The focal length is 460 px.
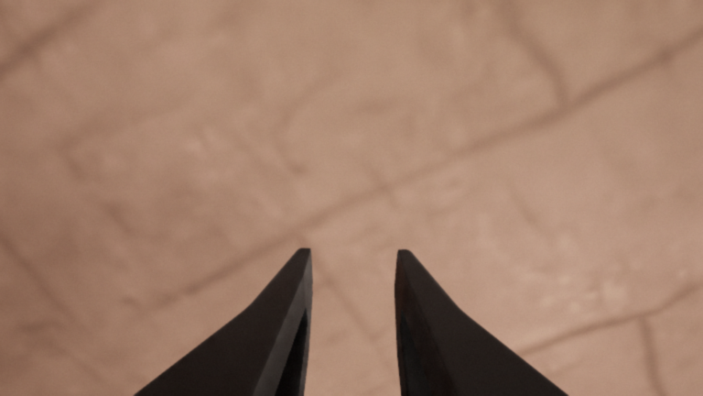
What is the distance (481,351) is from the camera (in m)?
0.07

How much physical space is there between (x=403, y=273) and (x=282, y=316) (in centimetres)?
3.3

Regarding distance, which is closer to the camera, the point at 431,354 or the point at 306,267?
the point at 431,354

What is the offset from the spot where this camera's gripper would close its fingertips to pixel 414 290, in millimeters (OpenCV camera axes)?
(12, 0, -29)

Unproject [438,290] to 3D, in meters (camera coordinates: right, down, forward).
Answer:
(0.017, 0.018, 0.089)

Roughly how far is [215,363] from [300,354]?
1.59 inches

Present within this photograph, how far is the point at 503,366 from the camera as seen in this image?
65 millimetres

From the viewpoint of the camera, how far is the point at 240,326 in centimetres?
7.4

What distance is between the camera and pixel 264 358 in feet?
0.21

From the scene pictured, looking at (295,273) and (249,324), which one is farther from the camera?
(295,273)

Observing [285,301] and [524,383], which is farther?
[285,301]

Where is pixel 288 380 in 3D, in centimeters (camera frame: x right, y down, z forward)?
(-1.3, 3.9, 9.9)

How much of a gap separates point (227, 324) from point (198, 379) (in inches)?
0.58

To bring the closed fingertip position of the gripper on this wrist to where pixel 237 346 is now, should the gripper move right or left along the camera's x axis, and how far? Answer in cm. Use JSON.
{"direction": "left", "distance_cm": 1.8}

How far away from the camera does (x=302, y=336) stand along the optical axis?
0.10 meters

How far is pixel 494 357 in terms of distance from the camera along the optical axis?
0.218ft

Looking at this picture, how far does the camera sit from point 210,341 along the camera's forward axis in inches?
2.75

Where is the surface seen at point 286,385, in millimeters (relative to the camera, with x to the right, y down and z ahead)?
(-14, 40, 98)

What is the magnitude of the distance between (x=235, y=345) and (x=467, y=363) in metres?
0.03

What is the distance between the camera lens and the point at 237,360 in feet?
0.21

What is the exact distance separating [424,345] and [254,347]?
0.094ft

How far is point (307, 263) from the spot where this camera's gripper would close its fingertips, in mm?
18

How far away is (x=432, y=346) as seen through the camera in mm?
72
